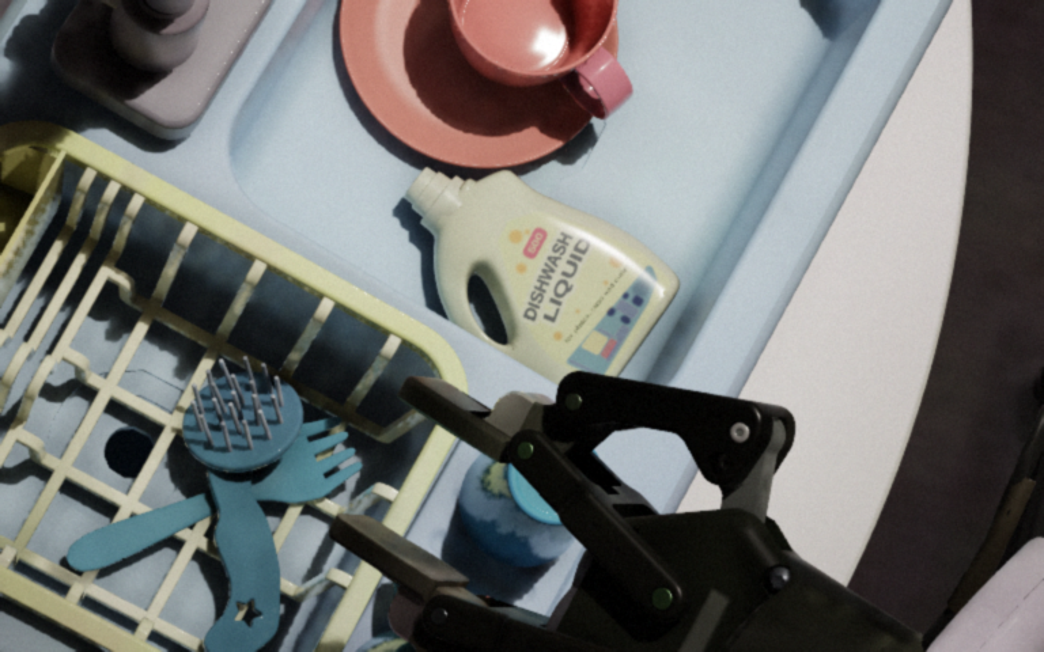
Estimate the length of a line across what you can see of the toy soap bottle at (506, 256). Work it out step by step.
Physical size ≈ 9.5 cm
Opposite edges: (405, 197), (645, 339)
Apparent size = √((645 − 405)² + (339 − 197)²) = 279 px
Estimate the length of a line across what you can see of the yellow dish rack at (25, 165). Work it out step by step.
Physical size ≈ 14.0 cm
Opposite edges: (39, 616), (251, 229)
Apparent size = √((251 − 39)² + (616 − 229)²) = 441 px
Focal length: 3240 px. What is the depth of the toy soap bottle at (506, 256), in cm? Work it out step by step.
Depth = focal length × physical size / apparent size = 3240 × 9.5 / 279 = 110.3 cm
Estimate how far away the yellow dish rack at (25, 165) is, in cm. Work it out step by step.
Depth = focal length × physical size / apparent size = 3240 × 14.0 / 441 = 102.9 cm
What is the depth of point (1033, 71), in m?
2.371
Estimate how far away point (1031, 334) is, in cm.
232.8
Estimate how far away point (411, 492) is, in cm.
102.5
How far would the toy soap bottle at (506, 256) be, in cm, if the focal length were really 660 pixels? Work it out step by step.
Depth = focal length × physical size / apparent size = 660 × 9.5 / 279 = 22.5 cm
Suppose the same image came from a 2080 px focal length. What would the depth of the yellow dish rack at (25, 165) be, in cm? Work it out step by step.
Depth = focal length × physical size / apparent size = 2080 × 14.0 / 441 = 66.0 cm
